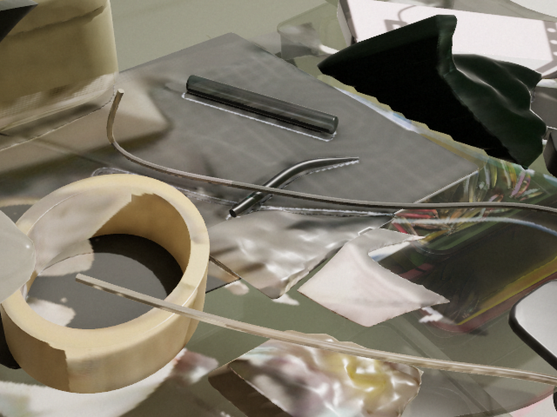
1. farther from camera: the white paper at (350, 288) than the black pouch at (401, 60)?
nope
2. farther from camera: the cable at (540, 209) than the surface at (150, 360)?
yep
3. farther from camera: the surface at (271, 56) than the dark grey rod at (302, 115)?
yep
